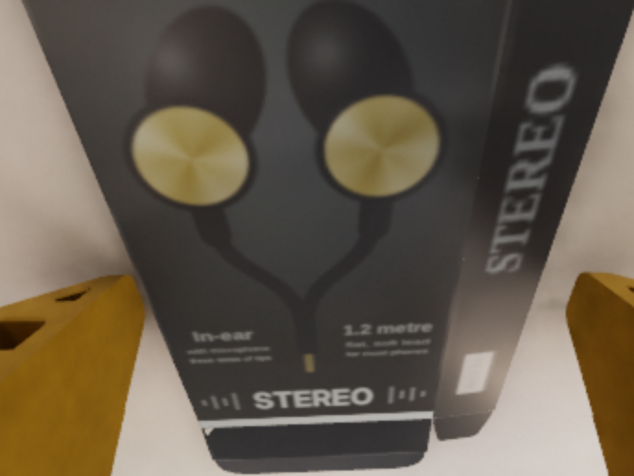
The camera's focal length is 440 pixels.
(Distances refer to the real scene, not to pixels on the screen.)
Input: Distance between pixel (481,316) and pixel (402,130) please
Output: 5.6 centimeters
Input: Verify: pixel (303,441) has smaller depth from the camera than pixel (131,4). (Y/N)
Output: N
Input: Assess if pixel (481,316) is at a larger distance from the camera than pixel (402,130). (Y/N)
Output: Y
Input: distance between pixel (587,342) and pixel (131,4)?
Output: 10.4 centimeters
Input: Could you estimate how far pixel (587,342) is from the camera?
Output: 9.2 centimeters
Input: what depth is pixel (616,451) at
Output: 8.4 centimeters
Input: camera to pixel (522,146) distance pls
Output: 7.8 centimeters
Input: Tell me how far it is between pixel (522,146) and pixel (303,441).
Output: 11.3 centimeters
